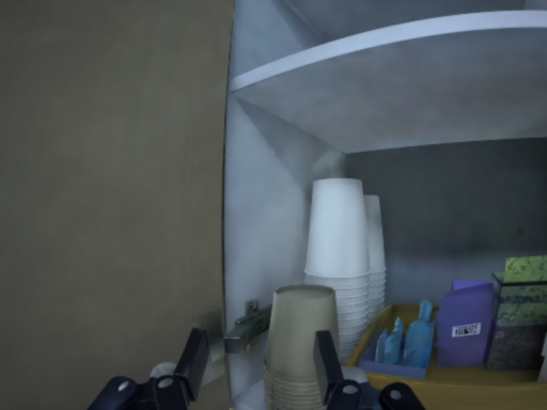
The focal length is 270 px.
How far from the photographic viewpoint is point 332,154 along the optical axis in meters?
0.41

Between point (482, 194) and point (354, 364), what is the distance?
1.021 feet

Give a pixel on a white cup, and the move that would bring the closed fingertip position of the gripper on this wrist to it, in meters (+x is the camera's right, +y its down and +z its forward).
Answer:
[343,245], offset (0.079, -0.033, 0.132)

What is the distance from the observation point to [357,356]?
226mm

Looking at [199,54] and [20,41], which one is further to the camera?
[199,54]

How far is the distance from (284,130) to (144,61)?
0.18 m

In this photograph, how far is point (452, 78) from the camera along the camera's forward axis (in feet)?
0.57

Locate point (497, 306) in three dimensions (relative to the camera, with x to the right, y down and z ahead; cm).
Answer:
(23.0, 10.5, 19.4)

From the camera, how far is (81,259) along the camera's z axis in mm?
113

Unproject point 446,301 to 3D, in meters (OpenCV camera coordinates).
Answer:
(0.181, 0.101, 0.229)

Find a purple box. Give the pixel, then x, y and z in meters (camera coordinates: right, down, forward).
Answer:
(465, 337), at (0.206, 0.143, 0.212)

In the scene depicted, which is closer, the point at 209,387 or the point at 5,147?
the point at 5,147

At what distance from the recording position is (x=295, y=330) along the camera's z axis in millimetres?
188

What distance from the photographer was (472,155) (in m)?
0.33

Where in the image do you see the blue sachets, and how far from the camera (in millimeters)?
[424, 333], 227 millimeters

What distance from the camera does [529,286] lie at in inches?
6.68

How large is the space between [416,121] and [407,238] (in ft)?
0.64

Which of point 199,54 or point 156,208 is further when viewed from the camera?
point 199,54

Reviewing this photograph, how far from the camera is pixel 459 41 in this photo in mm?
124
